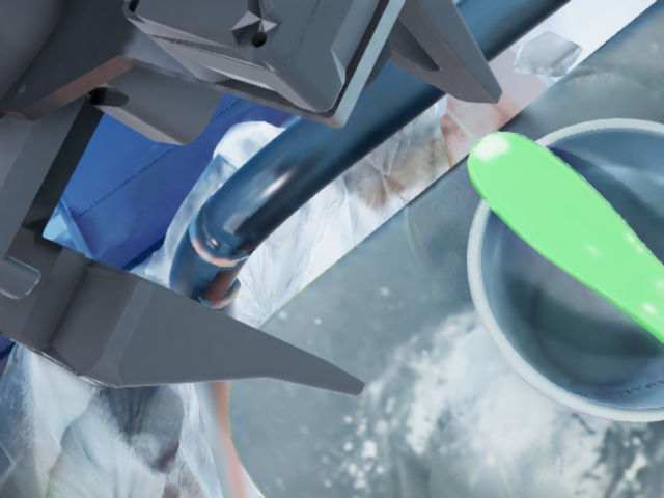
[request] Distance of the green plastic spatula near [501, 176] from the lens?
[reply] Approx. 0.479 metres.
[request] Could you estimate how far the surface at [390, 174] is from the camera?
[reply] Approx. 1.088 metres.
[request] depth from camera for the surface at [429, 88]
[reply] Approx. 0.518 metres.
[request] What's the range from the camera to the surface at [351, 147]?
[reply] Approx. 0.510 metres.
[request] Tell me the distance from the camera to the surface at [382, 398].
[reply] Approx. 0.523 metres.
